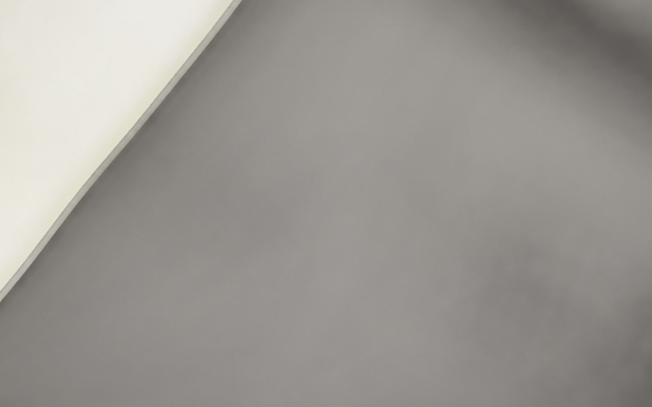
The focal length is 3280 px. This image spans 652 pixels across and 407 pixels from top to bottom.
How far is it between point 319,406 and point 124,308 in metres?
0.096

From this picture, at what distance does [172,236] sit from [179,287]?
2.3cm

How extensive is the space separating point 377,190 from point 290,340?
7.3 centimetres

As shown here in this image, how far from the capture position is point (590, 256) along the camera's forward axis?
136.7 cm

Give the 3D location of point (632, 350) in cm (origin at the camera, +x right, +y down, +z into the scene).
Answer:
(12.6, 6.1, 135.8)

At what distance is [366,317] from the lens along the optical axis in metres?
1.374

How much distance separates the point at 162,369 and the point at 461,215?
142 mm

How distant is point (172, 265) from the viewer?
1397 mm

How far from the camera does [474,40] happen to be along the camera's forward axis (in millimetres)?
1392

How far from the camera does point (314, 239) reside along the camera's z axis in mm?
1384

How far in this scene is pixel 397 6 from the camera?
1402 mm

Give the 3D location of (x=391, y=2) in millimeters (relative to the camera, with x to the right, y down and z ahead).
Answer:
(28, -86, 1403)

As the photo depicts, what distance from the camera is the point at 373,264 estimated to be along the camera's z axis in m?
1.378

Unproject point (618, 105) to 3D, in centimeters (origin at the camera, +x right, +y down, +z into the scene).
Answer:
(12.3, -4.1, 137.9)

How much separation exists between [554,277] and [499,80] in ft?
0.288

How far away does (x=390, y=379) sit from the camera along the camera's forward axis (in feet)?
4.492

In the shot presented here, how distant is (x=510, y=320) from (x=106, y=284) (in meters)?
0.175

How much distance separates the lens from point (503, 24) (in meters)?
1.392
